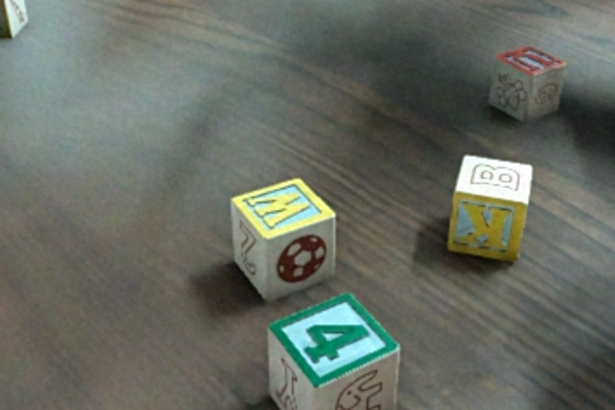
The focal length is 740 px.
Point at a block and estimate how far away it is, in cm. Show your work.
Location: (480, 228)
Opposite edges: (481, 255), (497, 160)
Size in pixels = sqrt((497 - 481)^2 + (255 - 160)^2) = 96 px
Real size ≈ 4.1 cm
Depth = focal length * real size / size in pixels = 740 * 4.1 / 96 = 31.6 cm
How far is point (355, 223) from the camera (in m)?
0.322
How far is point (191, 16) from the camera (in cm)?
52.6
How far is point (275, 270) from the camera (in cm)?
26.9
